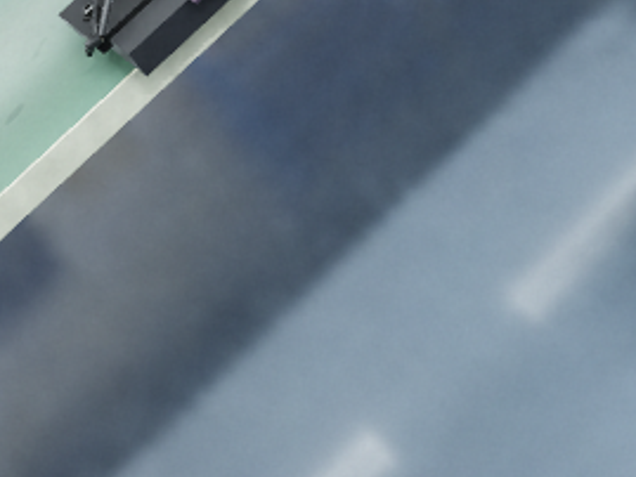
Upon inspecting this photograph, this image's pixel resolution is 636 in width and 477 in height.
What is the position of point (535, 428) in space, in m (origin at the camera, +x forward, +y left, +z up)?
(1.237, -0.250, -0.220)

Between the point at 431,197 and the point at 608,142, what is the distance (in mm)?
252

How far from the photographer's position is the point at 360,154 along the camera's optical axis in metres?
1.628

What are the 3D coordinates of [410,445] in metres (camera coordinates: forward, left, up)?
(1.294, -0.111, -0.253)

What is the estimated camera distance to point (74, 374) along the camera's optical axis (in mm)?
1625

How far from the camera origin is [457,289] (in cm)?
139.8

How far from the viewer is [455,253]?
143.4cm

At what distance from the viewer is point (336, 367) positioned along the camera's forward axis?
141.0cm

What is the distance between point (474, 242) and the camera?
1432 mm

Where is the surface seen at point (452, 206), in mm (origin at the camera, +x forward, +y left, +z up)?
(1484, -190, 46)

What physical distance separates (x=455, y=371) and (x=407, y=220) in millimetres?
267

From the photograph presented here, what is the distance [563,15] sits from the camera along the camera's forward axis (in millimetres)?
1608

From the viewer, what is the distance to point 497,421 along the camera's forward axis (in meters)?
1.262

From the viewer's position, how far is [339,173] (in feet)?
5.329
